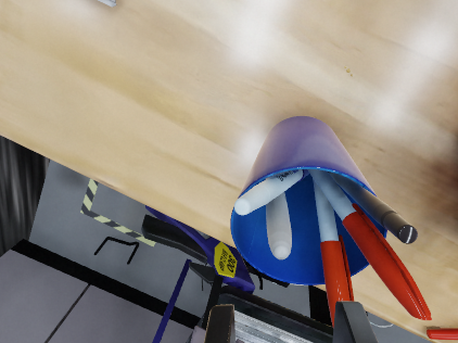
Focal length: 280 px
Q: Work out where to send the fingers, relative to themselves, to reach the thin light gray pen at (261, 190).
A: 0.7 centimeters to the left, 2.7 centimeters up and 3.9 centimeters forward.
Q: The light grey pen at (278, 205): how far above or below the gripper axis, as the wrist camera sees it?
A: 1.2 centimeters up.
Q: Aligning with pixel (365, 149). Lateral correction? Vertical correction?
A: 7.8 centimeters to the right and 1.0 centimeters up.
